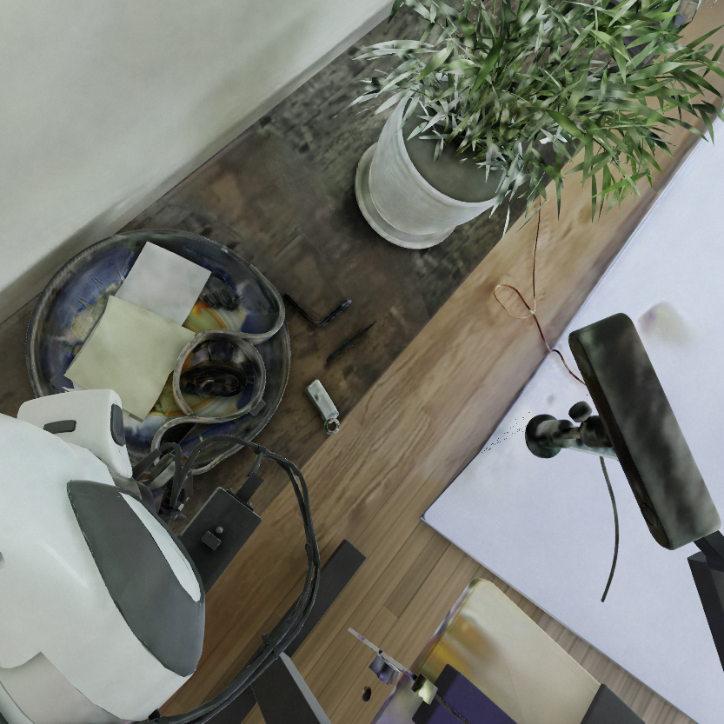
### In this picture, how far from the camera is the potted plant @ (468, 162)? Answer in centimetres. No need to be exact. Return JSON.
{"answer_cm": 67}

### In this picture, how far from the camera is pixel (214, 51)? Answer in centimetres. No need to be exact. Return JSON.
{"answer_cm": 54}

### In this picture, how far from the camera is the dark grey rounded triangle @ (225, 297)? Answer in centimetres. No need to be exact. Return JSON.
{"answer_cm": 69}

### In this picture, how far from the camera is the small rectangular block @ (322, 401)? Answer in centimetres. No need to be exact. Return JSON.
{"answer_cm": 71}

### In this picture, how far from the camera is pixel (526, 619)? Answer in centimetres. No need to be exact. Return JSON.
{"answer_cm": 83}

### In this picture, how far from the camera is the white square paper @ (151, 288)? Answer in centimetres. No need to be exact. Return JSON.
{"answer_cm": 66}

